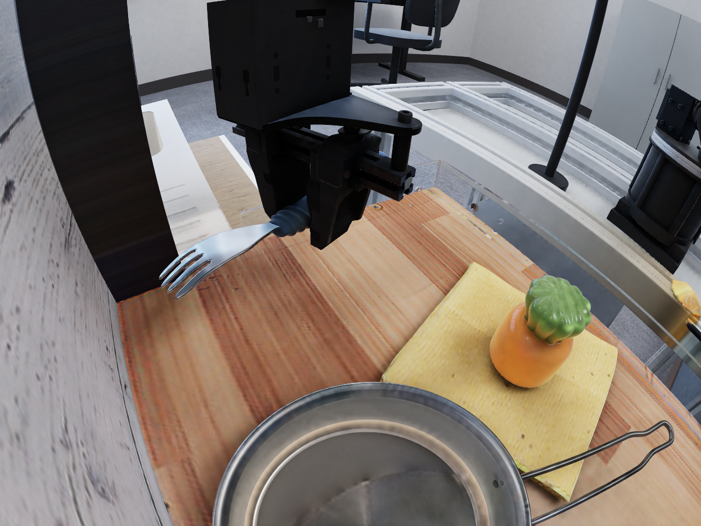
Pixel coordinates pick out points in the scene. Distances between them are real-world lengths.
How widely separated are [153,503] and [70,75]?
6.43 inches

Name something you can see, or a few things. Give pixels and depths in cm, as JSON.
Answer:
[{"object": "silver metal pan", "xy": [327, 453], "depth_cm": 12.8}, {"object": "fork", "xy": [212, 250], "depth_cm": 13.7}]

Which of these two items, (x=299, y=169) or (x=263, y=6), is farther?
(x=299, y=169)

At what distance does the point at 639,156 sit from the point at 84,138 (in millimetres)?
743

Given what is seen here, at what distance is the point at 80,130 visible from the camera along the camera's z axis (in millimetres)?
112

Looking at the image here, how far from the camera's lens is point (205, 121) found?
70.99 inches

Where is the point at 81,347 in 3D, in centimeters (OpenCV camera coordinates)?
(-9.3, 2.9, 9.6)

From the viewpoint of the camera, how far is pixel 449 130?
1.312ft

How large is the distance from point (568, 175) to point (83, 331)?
1.838ft

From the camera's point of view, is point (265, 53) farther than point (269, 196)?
No

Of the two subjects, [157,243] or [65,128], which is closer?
[65,128]

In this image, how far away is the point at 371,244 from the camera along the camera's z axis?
0.740 ft

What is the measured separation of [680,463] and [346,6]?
0.272 metres

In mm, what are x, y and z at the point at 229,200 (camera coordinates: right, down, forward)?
(-164, -84, 461)

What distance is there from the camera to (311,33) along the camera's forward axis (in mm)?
100

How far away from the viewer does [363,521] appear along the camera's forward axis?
10.9cm

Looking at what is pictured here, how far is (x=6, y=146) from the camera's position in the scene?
0.066 m

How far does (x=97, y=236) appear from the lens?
14.5 cm
